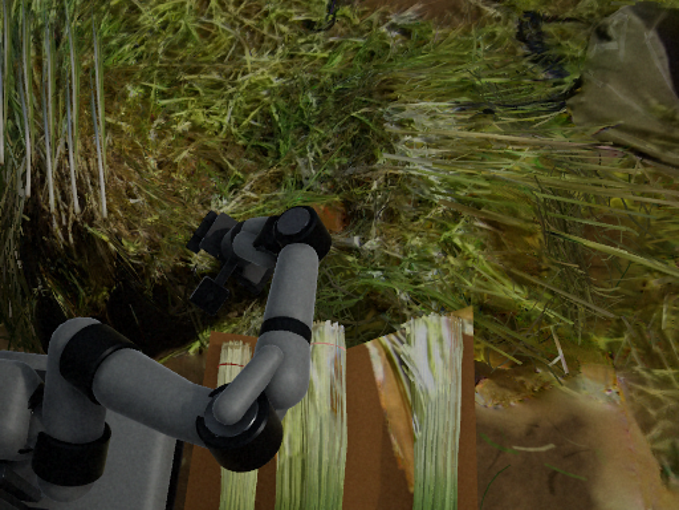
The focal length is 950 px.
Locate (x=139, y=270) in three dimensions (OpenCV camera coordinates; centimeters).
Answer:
(-38.6, 3.0, 184.1)

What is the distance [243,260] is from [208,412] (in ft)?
1.06

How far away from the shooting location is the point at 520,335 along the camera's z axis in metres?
1.89

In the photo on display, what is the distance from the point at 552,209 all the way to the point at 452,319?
1.231ft

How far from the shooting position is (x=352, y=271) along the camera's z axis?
6.155 feet

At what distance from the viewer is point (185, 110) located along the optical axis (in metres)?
2.03

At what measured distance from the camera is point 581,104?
2.16m

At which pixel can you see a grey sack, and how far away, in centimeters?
(606, 102), 218.2 centimeters

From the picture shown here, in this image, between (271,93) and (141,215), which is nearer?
(141,215)

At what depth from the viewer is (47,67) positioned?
1854 millimetres

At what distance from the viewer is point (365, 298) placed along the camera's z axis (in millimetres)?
1858

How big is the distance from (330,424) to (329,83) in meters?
0.87

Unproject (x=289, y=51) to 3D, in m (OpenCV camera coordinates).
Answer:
(-0.115, -0.470, 2.195)

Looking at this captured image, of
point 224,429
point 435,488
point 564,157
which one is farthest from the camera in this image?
point 564,157

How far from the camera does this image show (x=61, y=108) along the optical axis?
1.82 m

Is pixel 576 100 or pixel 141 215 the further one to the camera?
pixel 576 100

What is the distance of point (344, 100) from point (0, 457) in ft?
3.58

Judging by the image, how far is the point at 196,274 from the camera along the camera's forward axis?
1.90 metres
